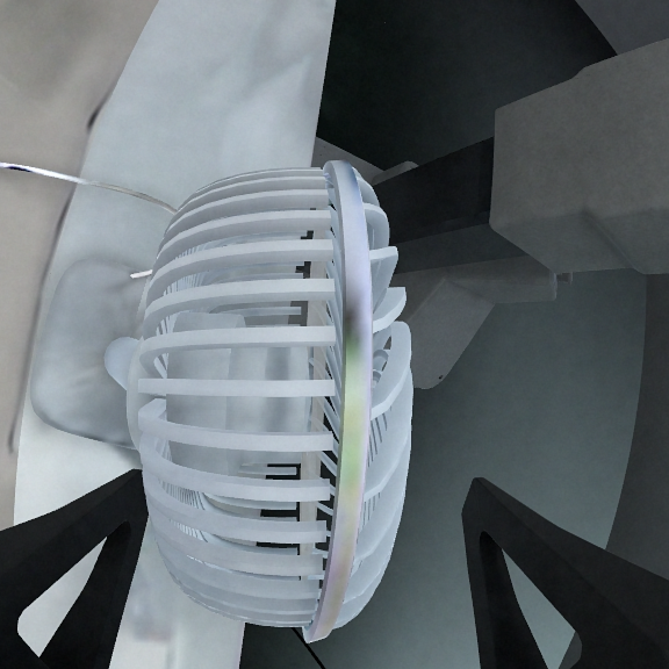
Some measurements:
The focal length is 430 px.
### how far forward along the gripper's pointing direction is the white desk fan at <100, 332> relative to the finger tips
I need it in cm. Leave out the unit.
11.8

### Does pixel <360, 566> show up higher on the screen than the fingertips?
no

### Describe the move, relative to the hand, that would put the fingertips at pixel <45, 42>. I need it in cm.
19.1 to the left, 18.4 up and 19.1 forward

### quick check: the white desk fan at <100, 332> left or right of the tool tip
left

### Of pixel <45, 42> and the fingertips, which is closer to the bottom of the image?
the fingertips

